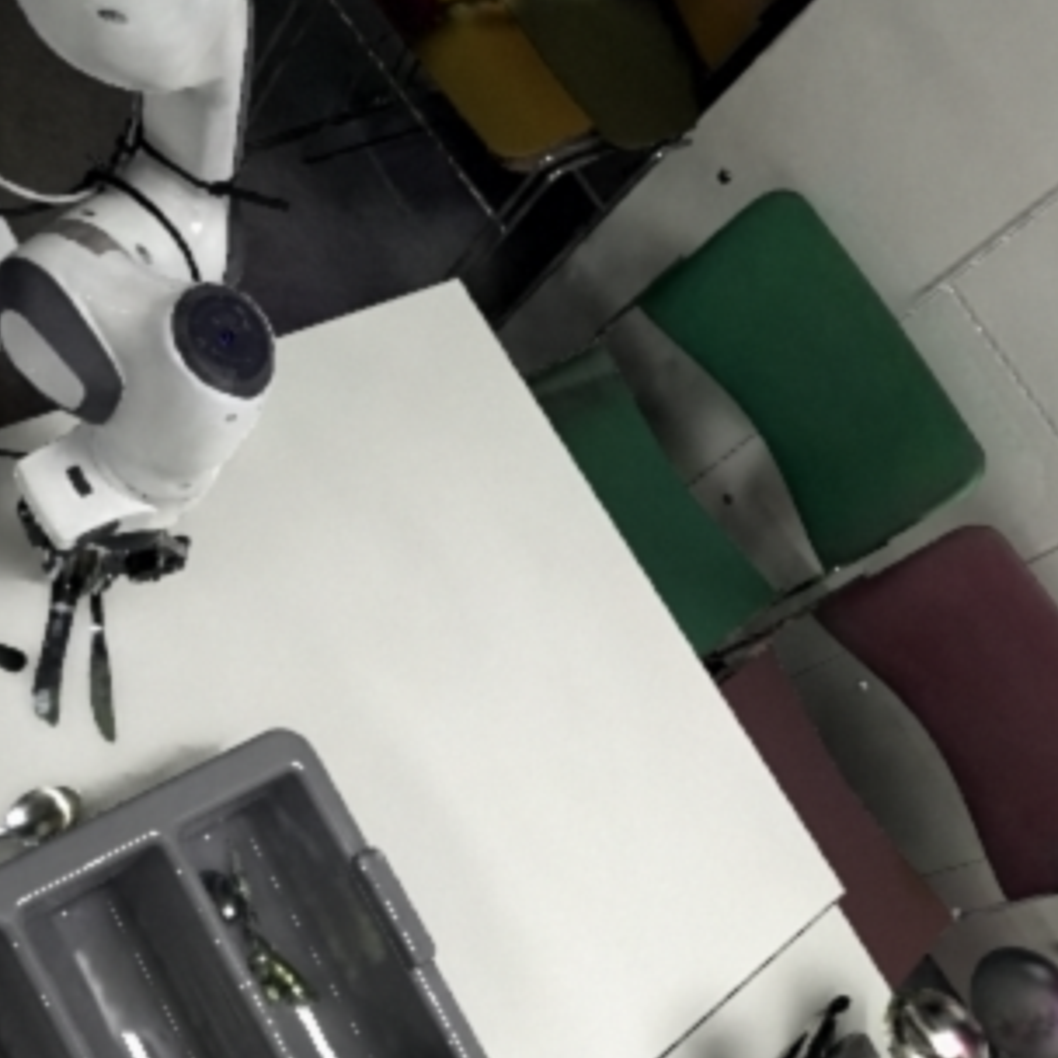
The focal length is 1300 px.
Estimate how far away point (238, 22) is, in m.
0.660
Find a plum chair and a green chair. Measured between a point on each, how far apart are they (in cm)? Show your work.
Plum chair: at (944, 645), depth ≈ 167.7 cm
Green chair: at (826, 405), depth ≈ 174.7 cm
Difference across the image ≈ 34.8 cm
Depth difference = 174.7 − 167.7 = 7.0 cm
Distance = √(difference across the image² + depth difference²) = √(34.8² + 7.0²) = 35.5 cm
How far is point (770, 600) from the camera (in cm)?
185.7
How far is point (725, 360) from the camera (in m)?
1.824
